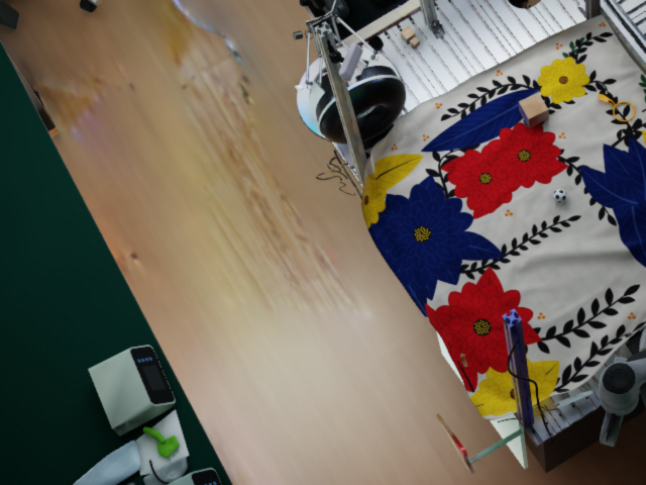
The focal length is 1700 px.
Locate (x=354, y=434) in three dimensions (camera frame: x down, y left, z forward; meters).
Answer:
(0.574, -0.095, 5.084)

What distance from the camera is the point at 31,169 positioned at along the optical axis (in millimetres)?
4711

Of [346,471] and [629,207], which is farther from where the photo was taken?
[346,471]

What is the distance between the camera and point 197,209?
17.797 feet

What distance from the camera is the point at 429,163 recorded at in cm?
454.8

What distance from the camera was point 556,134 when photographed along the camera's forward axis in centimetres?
452.5

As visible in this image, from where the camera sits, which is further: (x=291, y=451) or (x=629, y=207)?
(x=291, y=451)

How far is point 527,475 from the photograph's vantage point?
4967 mm

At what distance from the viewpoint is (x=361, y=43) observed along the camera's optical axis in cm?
471.8

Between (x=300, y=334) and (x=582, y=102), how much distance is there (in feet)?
3.97

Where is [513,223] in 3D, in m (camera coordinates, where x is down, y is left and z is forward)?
(-0.049, -0.497, 4.450)

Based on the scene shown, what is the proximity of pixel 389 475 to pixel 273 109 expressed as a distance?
127.0 cm

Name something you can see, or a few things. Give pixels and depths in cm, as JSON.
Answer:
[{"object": "white leaflet", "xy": [147, 443], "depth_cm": 437.4}, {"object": "instrument", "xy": [120, 376], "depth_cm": 436.7}, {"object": "wooden cube", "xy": [536, 115], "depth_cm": 448.9}]

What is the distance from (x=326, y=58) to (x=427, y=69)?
0.84 metres

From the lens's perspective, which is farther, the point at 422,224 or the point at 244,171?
the point at 244,171

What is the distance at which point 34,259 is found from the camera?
4610 mm

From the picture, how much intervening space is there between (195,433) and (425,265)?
0.74 m

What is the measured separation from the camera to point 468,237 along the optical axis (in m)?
4.45
